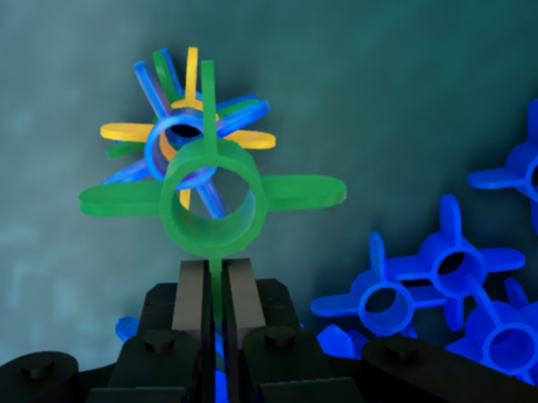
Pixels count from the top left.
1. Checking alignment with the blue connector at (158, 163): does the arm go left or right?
Left.
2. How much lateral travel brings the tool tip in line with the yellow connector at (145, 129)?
Left: 2.2 centimetres.
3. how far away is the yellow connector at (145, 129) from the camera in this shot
22.8 centimetres.
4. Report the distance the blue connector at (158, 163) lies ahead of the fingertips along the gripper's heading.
6.4 centimetres.
